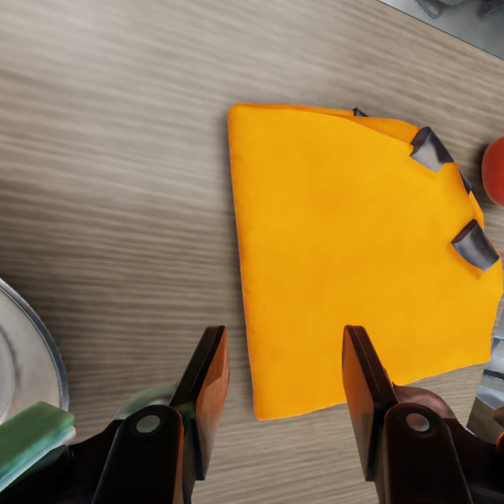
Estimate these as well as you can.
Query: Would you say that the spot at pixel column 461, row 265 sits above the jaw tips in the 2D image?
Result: Yes.
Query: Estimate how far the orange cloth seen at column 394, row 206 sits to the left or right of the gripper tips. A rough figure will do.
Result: 5 centimetres right.
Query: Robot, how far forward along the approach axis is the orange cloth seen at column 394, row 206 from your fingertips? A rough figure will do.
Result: About 6 centimetres.
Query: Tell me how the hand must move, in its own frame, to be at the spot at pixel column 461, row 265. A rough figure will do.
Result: 10 centimetres right, 0 centimetres up and 8 centimetres forward.
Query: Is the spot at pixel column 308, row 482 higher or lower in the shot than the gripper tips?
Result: Lower.
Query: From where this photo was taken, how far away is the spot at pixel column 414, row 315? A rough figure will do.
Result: About 18 centimetres.
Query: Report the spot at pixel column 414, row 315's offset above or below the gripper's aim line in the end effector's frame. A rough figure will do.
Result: 2 centimetres down.
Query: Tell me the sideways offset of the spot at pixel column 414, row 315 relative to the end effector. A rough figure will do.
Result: 7 centimetres right.
